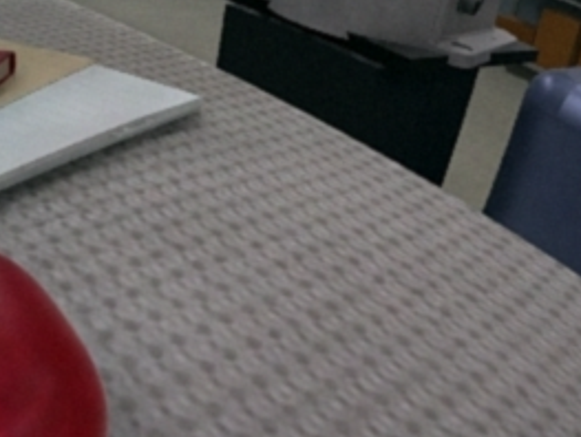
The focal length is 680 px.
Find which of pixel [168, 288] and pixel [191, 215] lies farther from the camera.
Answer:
pixel [191, 215]
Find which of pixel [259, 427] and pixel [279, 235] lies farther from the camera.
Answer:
pixel [279, 235]
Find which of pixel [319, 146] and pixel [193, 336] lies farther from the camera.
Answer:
pixel [319, 146]
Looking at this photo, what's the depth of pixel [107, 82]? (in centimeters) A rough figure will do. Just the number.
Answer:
27
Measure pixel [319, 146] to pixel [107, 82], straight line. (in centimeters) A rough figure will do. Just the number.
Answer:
9
